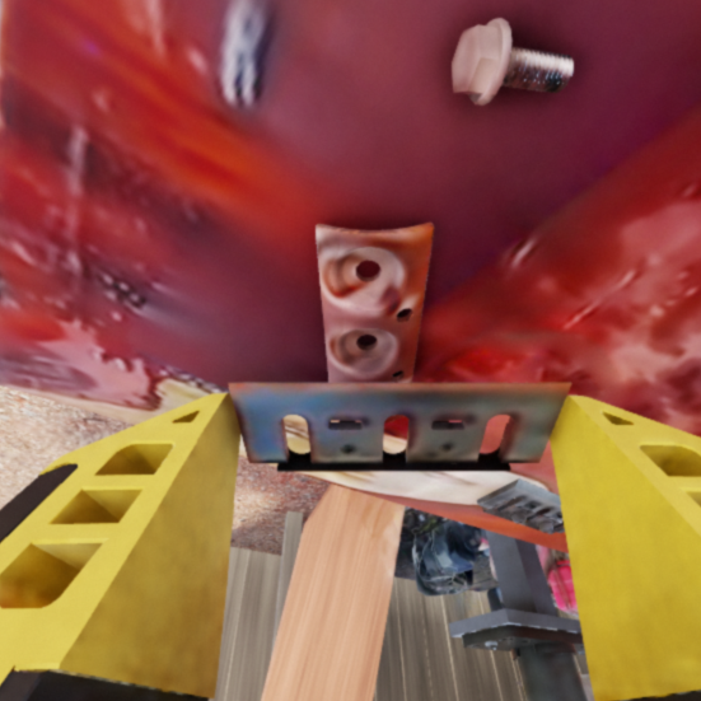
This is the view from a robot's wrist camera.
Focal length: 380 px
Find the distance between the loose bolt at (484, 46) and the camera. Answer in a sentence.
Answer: The camera is 0.06 m from the loose bolt at (484, 46).
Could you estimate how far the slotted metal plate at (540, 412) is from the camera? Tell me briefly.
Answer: Somewhere near 0.09 m.
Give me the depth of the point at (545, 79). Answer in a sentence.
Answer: It's roughly 0.07 m from the lens.
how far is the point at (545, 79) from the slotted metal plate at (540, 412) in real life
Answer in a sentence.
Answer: That's roughly 0.07 m.
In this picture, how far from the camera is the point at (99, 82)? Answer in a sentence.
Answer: That's 0.08 m.
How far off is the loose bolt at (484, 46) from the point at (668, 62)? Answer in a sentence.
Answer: That's roughly 0.04 m.
